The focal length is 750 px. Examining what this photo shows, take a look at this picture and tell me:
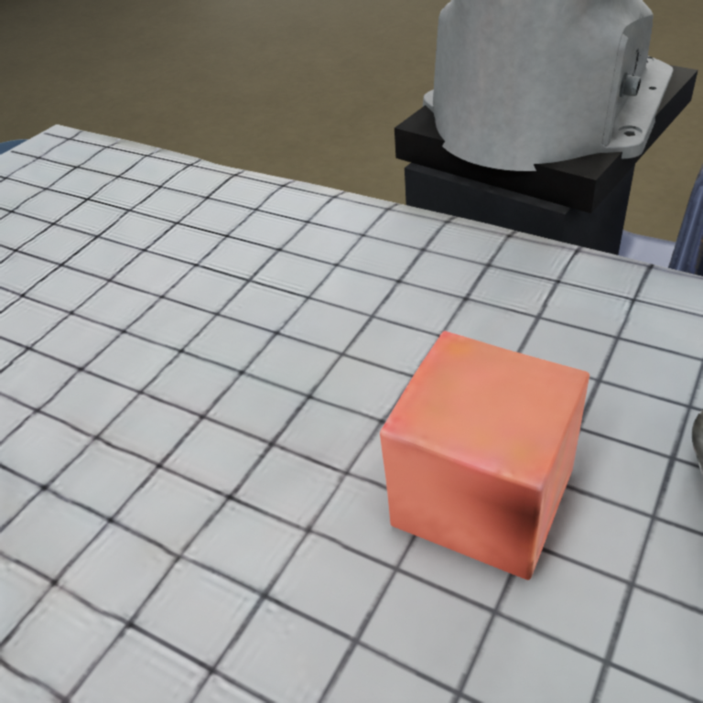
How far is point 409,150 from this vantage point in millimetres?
607

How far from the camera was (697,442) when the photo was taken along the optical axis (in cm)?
35.1

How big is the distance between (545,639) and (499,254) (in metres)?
0.27

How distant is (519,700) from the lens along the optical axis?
0.29m

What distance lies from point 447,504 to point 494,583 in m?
0.04

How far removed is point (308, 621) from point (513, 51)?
0.39 m

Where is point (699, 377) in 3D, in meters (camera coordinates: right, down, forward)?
(0.191, 0.014, 0.410)

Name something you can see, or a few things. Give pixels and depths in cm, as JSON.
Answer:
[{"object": "orange red cube", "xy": [474, 440], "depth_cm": 30.4}]

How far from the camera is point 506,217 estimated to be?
1.883 ft

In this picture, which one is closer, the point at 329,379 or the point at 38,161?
the point at 329,379

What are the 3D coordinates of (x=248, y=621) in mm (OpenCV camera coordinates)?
(-45, 119, 330)

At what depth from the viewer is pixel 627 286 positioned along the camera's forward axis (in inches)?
18.57

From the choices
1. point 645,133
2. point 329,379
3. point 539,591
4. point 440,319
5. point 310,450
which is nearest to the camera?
point 539,591

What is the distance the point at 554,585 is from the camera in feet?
1.08

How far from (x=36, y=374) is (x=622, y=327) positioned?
14.06 inches

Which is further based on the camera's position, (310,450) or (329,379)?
(329,379)

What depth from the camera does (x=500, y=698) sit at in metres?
0.30

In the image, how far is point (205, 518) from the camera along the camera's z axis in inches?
14.63
